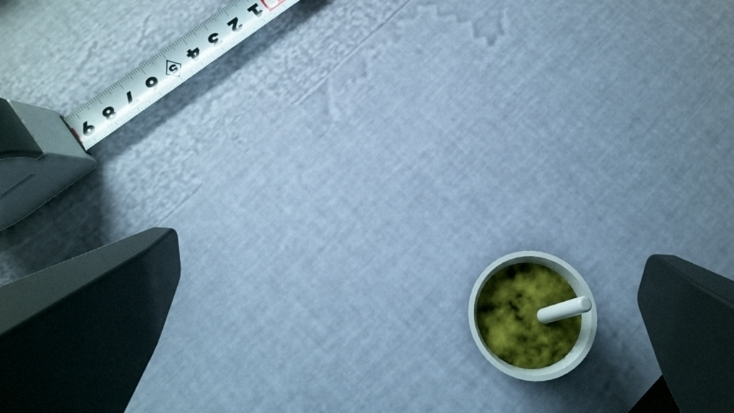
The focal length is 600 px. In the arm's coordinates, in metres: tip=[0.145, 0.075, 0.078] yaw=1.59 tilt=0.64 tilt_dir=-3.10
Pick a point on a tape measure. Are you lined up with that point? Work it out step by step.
Tape measure: pixel (42, 138)
Going straight down, the gripper lands at: (392, 300)
Offset right in the picture ~ -0.123 m
Offset up in the picture ~ 0.047 m
Picture right, in the arm's axes = (cos(yaw), sin(yaw)) = (cos(1.59), sin(1.59)) = (-0.019, 1.000)
Picture up, in the arm's axes = (-sin(yaw), cos(yaw)) = (-1.000, -0.019)
Move = offset right * picture right + offset up * picture up = -0.123 * (-0.019, 1.000) + 0.047 * (-1.000, -0.019) = (-0.045, -0.124) m
Target = tip + move = (0.145, 0.075) + (-0.045, -0.124) = (0.100, -0.049) m
Length of the move = sqrt((-0.045)**2 + (-0.124)**2) = 0.132 m
Lined up (within 0.02 m)? 0.132 >= 0.02, so no
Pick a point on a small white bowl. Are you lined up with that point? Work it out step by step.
Small white bowl: pixel (530, 307)
Going straight down, the gripper lands at: (392, 300)
Offset right in the picture ~ 0.045 m
Offset up in the picture ~ -0.001 m
Picture right, in the arm's axes = (cos(yaw), sin(yaw)) = (cos(1.59), sin(1.59)) = (-0.019, 1.000)
Picture up, in the arm's axes = (-sin(yaw), cos(yaw)) = (-1.000, -0.019)
Move = offset right * picture right + offset up * picture up = 0.045 * (-0.019, 1.000) + (-0.001) * (-1.000, -0.019) = (0.000, 0.045) m
Target = tip + move = (0.145, 0.075) + (0.000, 0.045) = (0.145, 0.120) m
Length of the move = sqrt(0.000**2 + 0.045**2) = 0.045 m
Lined up (within 0.02 m)? 0.045 >= 0.02, so no
